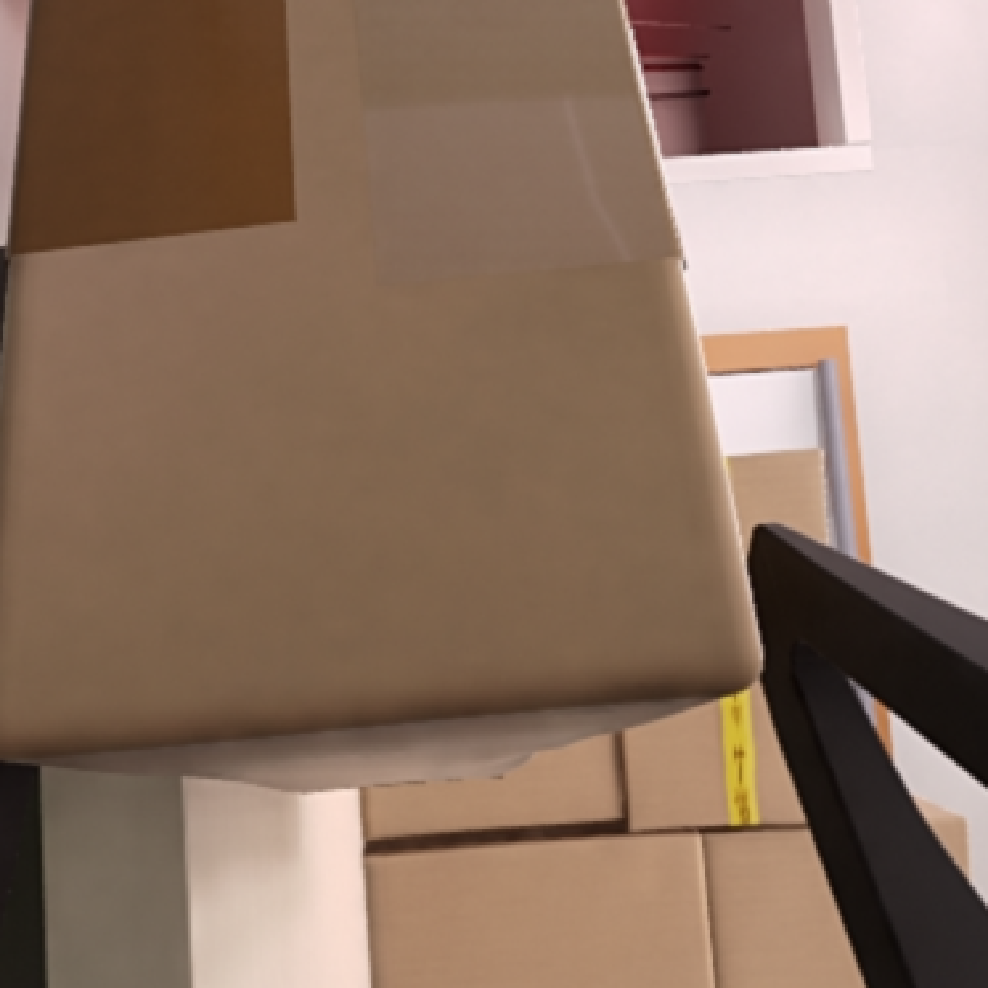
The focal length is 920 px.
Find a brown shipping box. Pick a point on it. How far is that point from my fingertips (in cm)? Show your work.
Where the fingertips would meet: at (388, 589), depth ≈ 11.7 cm
Brown shipping box: at (414, 263), depth ≈ 9.2 cm
Forward = object depth - fingertip depth = 9.2 - 11.7 = -2.5 cm
Right of the fingertips ≈ 0.2 cm
Down from the fingertips ≈ -3.6 cm
Distance = √(forward² + right² + down²) = √((-2.5)² + 0.2² + (-3.6)²) = 4.4 cm
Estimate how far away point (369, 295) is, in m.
0.091
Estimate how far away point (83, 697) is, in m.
0.080
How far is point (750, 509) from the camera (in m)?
0.632
